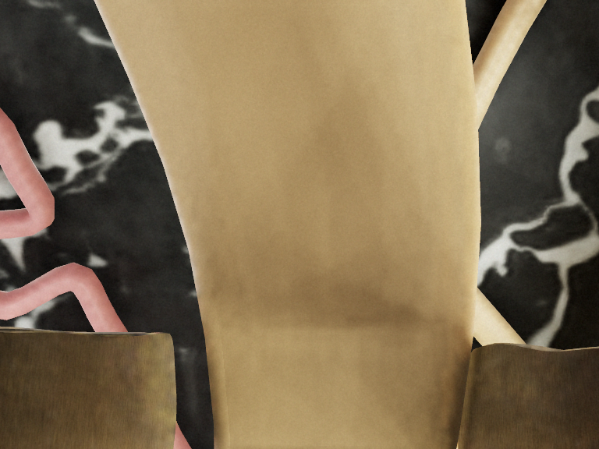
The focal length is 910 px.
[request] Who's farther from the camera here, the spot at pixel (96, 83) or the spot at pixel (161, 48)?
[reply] spot at pixel (96, 83)
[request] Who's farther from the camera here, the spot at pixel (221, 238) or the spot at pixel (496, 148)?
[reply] spot at pixel (496, 148)
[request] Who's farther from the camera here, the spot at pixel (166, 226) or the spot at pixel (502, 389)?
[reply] spot at pixel (166, 226)
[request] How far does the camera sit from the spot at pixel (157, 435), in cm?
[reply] 9.1
